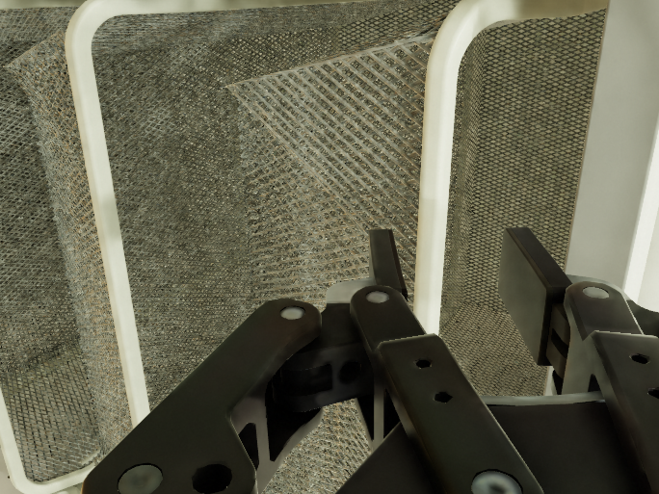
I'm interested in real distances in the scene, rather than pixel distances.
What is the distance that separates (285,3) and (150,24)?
0.279ft

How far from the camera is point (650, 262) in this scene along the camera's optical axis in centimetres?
74.4

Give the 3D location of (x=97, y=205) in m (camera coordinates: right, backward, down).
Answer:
(-0.125, -0.314, -0.023)

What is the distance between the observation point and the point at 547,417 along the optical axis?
97 millimetres

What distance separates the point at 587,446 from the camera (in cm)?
8.9

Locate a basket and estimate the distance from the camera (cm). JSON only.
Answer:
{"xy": [431, 177], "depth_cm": 20.6}

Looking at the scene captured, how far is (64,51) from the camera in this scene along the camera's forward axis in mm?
302

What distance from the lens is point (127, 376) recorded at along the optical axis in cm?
36.1

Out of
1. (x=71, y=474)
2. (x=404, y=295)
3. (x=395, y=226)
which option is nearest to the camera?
(x=404, y=295)

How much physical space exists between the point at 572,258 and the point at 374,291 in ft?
0.311

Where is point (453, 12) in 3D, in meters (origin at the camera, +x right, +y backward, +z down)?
(0.041, -0.190, -0.077)

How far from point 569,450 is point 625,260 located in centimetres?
11.4

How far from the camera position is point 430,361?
0.325ft

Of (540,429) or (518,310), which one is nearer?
(540,429)

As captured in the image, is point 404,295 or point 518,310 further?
point 518,310

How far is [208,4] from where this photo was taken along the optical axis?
1.019 feet

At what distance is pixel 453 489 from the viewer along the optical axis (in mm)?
75

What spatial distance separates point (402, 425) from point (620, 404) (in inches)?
1.30
